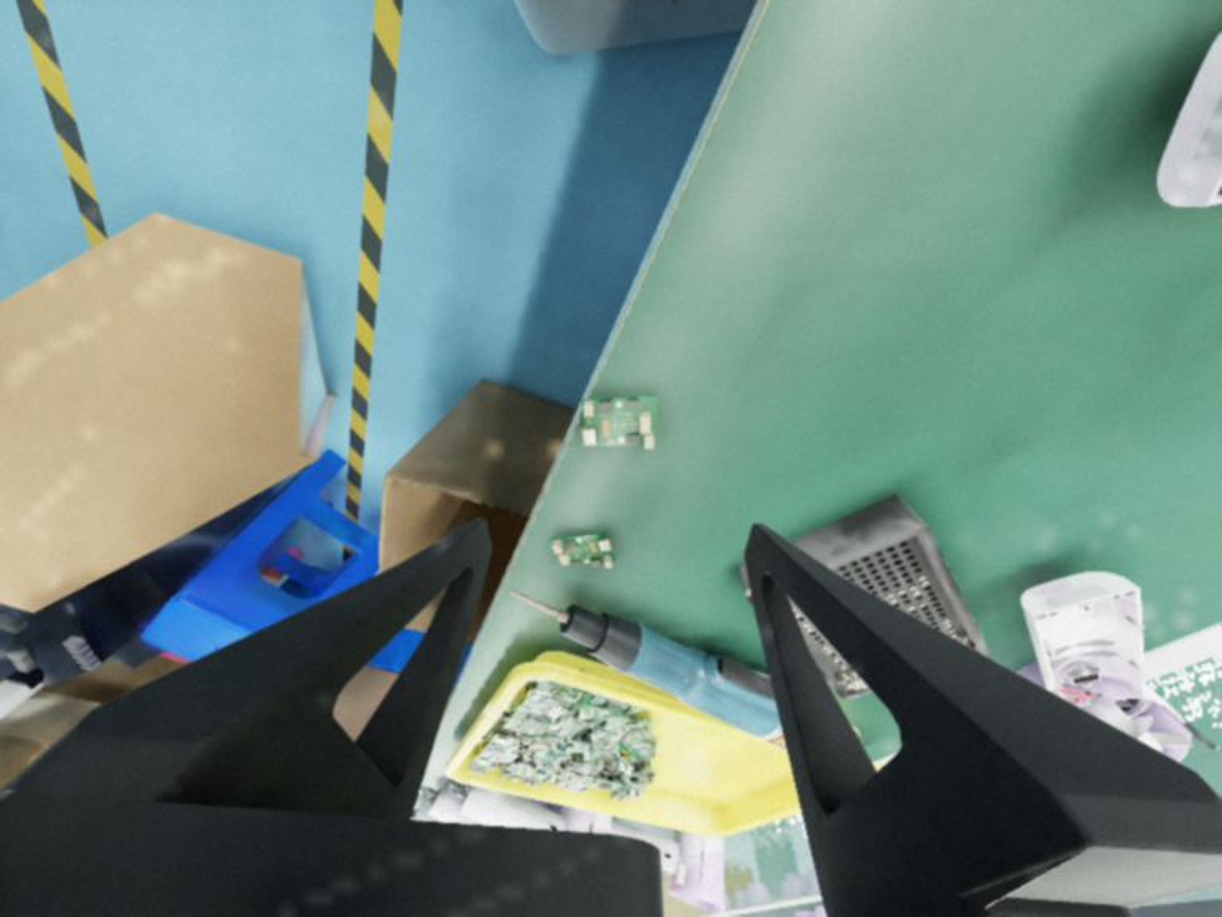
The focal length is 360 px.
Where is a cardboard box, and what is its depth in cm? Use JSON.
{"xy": [153, 379], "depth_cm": 66.6}
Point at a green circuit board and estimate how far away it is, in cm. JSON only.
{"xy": [600, 427], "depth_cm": 15.7}
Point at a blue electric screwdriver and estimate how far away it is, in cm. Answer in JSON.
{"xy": [662, 666], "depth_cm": 22.0}
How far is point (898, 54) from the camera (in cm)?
9.6
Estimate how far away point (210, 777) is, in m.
0.041
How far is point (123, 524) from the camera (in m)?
0.631
